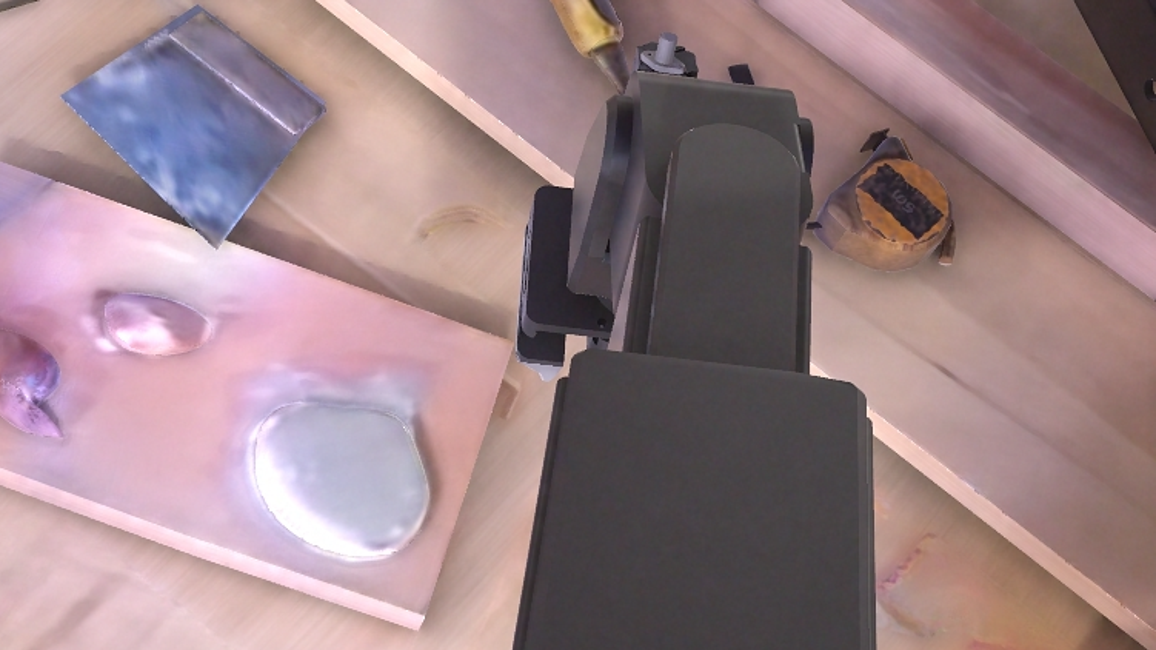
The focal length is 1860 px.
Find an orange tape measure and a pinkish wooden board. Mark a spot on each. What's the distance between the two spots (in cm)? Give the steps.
Orange tape measure: pixel (907, 221), depth ≈ 91.1 cm
Pinkish wooden board: pixel (60, 333), depth ≈ 88.5 cm
Offset in the image plane ≈ 41.4 cm
Depth offset = 91.1 - 88.5 = 2.6 cm
Distance = √(offset in the image plane² + depth offset²) = √(41.4² + 2.6²) = 41.5 cm
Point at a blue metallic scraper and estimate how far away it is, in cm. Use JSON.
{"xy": [183, 83], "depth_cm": 95.4}
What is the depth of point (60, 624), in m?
0.859
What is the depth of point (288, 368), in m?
0.891
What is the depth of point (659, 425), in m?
0.487
